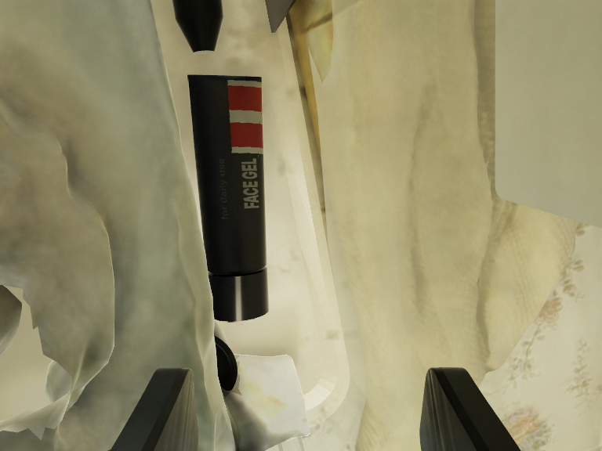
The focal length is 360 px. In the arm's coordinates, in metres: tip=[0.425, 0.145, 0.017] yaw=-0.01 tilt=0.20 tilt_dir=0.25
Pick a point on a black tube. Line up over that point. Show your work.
Black tube: at (233, 135)
Where the gripper would land: (262, 241)
Error right in the image ~ -0.012 m
Error up in the image ~ 0.054 m
Image right, in the arm's axes = (cos(yaw), sin(yaw)) = (cos(-0.01), sin(-0.01)) = (1.000, -0.010)
Image up, in the arm's axes = (-sin(yaw), cos(yaw)) = (0.010, 1.000)
Move = error right * image right + error up * image up = -0.012 * (1.000, -0.010) + 0.054 * (0.010, 1.000) = (-0.011, 0.054) m
Target = tip + move = (0.425, 0.145) + (-0.011, 0.054) = (0.414, 0.199) m
Distance to move = sqrt((-0.011)**2 + 0.054**2) = 0.055 m
Lined up before moving (within 0.02 m)? 0.055 >= 0.02, so no
